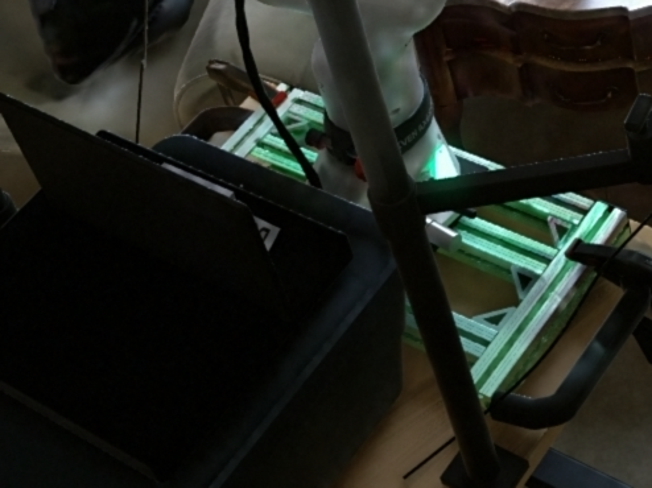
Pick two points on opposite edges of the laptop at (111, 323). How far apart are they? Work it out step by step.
Real size ≈ 26.9 cm
Opposite edges: (66, 428), (182, 163)
Size in pixels = √((182 − 66)² + (428 − 163)²) = 289 px
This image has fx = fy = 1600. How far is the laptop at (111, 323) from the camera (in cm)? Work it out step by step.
Depth = focal length × real size ÷ size in pixels = 1600 × 26.9 ÷ 289 = 148.9 cm
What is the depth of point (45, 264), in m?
1.611
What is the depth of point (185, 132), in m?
2.015
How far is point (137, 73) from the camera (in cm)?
250.3
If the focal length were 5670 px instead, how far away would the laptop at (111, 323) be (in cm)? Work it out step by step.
Depth = focal length × real size ÷ size in pixels = 5670 × 26.9 ÷ 289 = 527.8 cm
